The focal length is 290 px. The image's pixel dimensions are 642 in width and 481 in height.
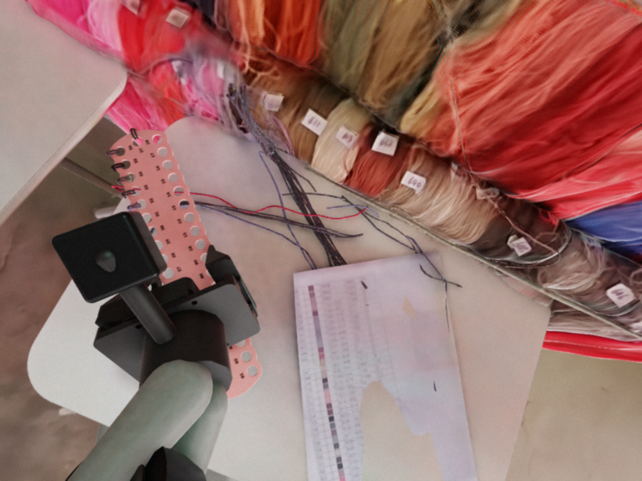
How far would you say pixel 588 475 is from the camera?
130.6 centimetres

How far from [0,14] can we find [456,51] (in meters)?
0.56

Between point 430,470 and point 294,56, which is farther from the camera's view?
point 430,470

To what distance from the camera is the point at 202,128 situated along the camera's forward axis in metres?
0.39

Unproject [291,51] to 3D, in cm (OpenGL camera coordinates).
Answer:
(-3.1, 19.9, -30.8)

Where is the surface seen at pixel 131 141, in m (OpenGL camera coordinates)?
(-0.205, 0.108, -0.316)

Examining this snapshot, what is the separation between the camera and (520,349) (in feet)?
1.31

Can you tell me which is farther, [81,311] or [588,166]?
[81,311]

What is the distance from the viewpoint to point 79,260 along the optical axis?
159 millimetres

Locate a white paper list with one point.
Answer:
(408, 354)

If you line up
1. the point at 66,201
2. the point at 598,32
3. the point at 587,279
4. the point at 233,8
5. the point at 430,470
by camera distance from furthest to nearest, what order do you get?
the point at 66,201
the point at 430,470
the point at 587,279
the point at 233,8
the point at 598,32

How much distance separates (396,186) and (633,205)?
0.22m

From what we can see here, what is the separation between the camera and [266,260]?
375 millimetres

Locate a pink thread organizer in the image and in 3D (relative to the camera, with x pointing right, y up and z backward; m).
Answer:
(143, 164), at (-0.190, 0.082, -0.314)

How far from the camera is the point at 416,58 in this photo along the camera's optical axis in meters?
0.24

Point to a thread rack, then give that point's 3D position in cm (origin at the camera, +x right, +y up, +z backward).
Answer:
(543, 289), at (26.7, -5.9, -34.9)

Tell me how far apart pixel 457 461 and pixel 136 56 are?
2.115 feet

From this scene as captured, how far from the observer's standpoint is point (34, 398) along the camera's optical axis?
110.1 centimetres

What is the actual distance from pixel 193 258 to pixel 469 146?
30.6cm

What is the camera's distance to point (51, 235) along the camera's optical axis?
119.3cm
